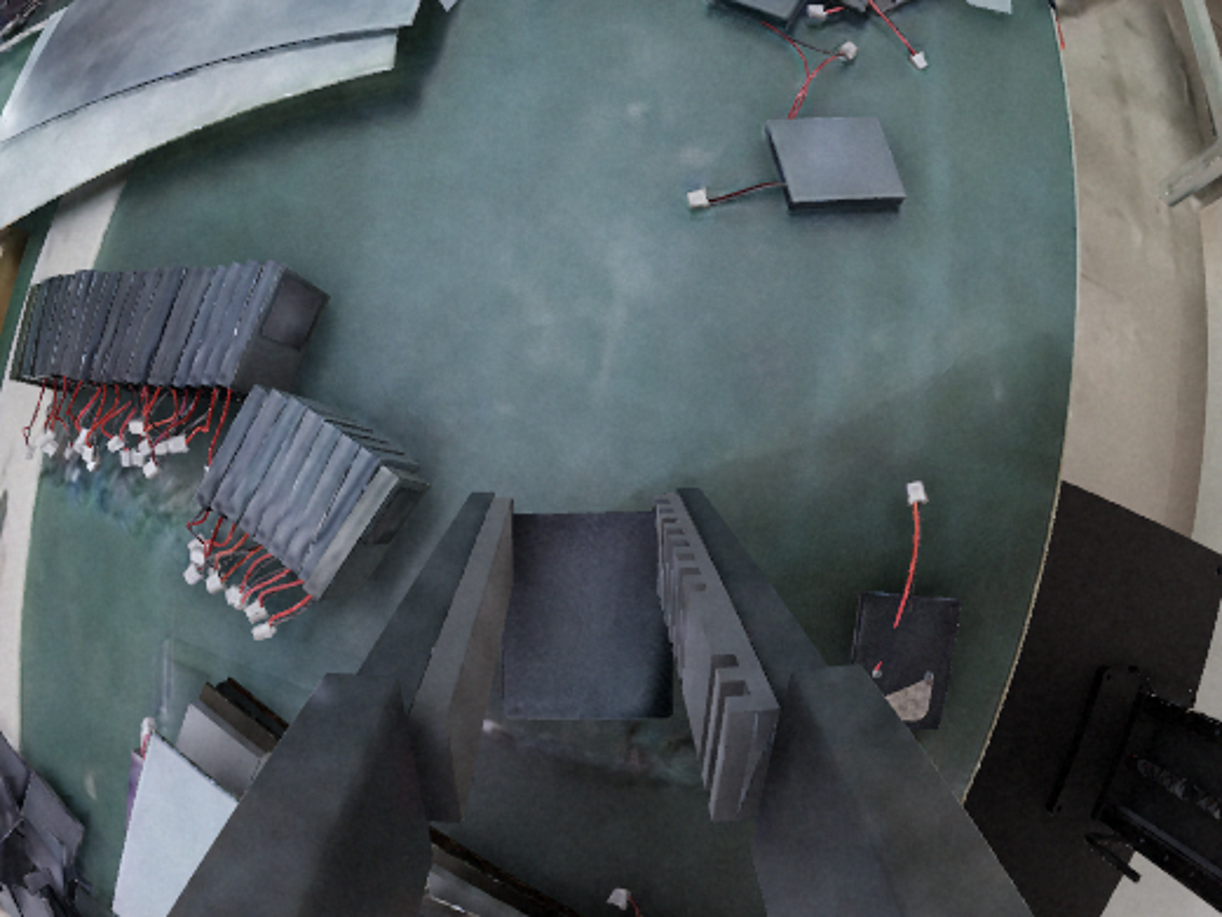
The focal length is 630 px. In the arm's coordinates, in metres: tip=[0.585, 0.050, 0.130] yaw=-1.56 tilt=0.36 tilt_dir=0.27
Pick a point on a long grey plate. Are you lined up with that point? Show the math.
Long grey plate: at (202, 1)
Spot straight below the gripper: (602, 525)
Gap right in the picture ≈ -0.126 m
Gap up in the picture ≈ 0.180 m
Picture right, in the arm's axes = (cos(yaw), sin(yaw)) = (cos(-1.56), sin(-1.56)) = (0.011, -1.000)
Picture up, in the arm's axes = (-sin(yaw), cos(yaw)) = (1.000, 0.011)
Move = gap right * picture right + gap up * picture up = -0.126 * (0.011, -1.000) + 0.180 * (1.000, 0.011) = (0.179, 0.128) m
Target = tip + move = (0.585, 0.050) + (0.179, 0.128) = (0.764, 0.178) m
Distance to move = sqrt(0.179^2 + 0.128^2) = 0.220 m
Lined up (within 0.02 m)? 0.220 >= 0.02, so no
